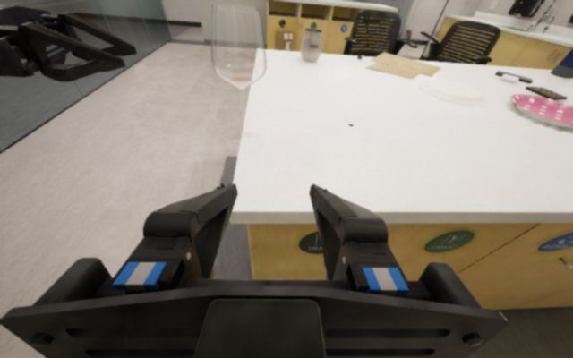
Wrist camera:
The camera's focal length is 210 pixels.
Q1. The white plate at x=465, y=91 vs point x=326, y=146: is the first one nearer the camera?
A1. No.

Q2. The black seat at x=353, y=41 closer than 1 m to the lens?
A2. No.

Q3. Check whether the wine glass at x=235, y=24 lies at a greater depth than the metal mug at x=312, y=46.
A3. No.

